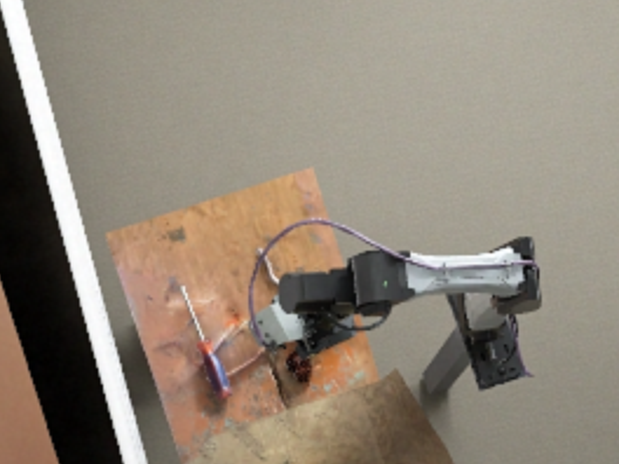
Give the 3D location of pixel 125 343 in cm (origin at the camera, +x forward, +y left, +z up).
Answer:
(438.1, 34.9, -21.1)

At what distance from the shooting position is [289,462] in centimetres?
360.9

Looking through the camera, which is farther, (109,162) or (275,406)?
(109,162)

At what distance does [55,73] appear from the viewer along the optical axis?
14.681ft

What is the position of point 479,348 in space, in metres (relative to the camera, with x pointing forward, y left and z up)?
(3.643, -0.270, -0.185)

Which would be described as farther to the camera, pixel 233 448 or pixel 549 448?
pixel 549 448

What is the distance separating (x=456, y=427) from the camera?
14.360 ft

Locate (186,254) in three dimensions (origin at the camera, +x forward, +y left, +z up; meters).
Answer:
(3.667, 0.196, -0.035)

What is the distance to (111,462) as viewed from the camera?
14.227ft

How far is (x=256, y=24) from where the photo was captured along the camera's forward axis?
4512 mm

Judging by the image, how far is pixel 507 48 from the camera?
14.847ft

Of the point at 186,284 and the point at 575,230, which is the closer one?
the point at 186,284

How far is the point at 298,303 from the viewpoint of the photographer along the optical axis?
10.304 ft

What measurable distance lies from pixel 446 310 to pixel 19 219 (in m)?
0.836

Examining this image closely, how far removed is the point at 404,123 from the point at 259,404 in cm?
102.3

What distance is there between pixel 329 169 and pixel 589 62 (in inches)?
22.20

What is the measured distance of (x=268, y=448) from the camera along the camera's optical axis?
361.2 centimetres

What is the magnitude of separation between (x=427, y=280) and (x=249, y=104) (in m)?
1.401

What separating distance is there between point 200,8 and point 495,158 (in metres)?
0.650

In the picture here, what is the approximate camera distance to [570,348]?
441.6 centimetres

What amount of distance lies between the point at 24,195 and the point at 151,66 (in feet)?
1.152
